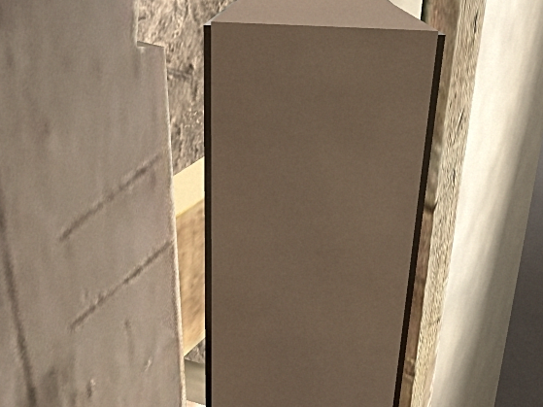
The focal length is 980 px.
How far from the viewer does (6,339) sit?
9.78 inches

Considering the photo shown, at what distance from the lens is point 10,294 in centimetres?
24.5

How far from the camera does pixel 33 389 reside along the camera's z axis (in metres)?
0.265

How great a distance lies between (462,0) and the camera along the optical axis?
54.5cm

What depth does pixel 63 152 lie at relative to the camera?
0.251 meters

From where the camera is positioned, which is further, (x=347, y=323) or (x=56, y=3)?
(x=56, y=3)

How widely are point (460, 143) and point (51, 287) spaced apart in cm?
40.4

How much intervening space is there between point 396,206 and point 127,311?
10.53 inches

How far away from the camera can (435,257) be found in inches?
25.21

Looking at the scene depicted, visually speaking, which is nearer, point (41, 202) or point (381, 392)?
point (381, 392)

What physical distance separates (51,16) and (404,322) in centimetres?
20.5

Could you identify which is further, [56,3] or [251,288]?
[56,3]

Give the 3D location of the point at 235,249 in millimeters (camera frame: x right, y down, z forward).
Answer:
(-2, 2, 41)

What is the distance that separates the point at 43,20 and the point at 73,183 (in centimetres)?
4.6

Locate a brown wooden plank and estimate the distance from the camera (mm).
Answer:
[287, 80], 38 mm

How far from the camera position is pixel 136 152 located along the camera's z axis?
0.928ft

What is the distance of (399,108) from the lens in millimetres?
38

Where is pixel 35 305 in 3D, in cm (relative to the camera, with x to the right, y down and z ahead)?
(-6.2, 2.7, 25.6)
